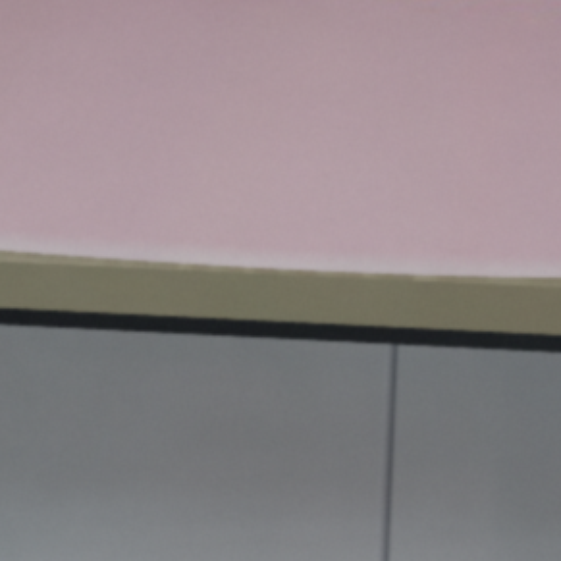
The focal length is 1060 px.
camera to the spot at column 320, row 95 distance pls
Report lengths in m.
0.379 meters
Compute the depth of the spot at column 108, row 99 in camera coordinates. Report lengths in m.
0.382 meters
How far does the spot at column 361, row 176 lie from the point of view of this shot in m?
0.348 meters
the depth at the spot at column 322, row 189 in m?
0.344 meters
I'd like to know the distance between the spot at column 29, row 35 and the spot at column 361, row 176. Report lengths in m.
0.151 meters
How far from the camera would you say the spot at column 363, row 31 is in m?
0.405 meters
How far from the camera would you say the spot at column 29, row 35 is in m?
0.412 meters
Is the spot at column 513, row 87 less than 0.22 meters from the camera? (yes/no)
no
